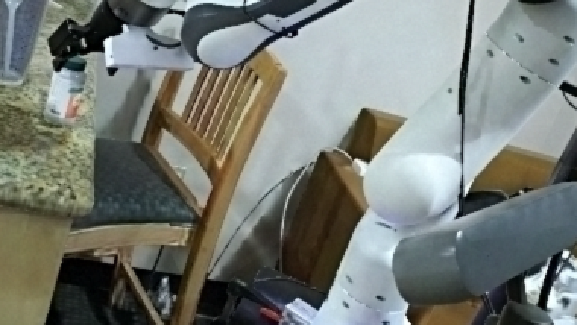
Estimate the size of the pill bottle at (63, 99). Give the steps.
Physical size ≈ 8.9 cm
Opposite edges: (57, 122), (71, 70)
Apparent size = sqrt((71 - 57)^2 + (122 - 70)^2) = 54 px
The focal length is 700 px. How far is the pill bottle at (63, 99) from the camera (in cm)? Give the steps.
Distance from the camera = focal length * physical size / apparent size = 700 * 8.9 / 54 = 115.4 cm
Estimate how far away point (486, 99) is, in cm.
83.7
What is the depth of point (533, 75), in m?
0.81
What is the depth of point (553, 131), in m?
2.51
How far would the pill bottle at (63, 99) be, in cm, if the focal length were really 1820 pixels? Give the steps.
Distance from the camera = focal length * physical size / apparent size = 1820 * 8.9 / 54 = 300.0 cm
